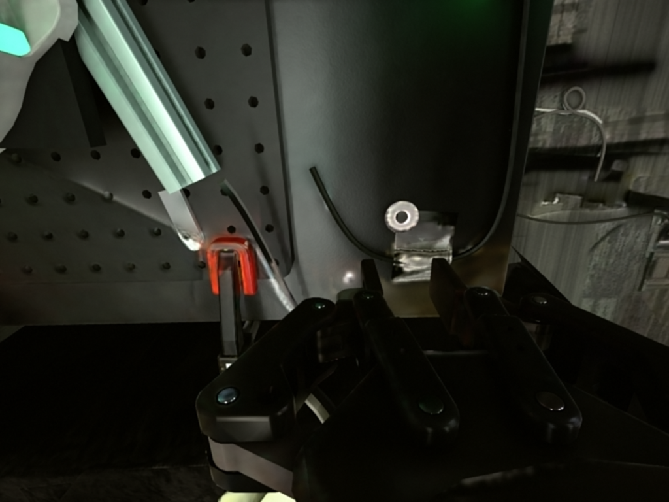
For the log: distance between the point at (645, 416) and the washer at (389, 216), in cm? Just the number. 16.1
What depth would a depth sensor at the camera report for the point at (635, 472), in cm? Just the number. 3.6
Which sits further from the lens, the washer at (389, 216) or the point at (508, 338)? washer at (389, 216)
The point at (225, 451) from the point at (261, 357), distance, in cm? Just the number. 2.4
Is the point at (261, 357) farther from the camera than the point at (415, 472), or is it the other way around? point at (261, 357)
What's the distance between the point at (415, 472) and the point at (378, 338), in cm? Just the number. 3.5
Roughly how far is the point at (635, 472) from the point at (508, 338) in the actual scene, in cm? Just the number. 5.8
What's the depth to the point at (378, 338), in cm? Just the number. 9.4
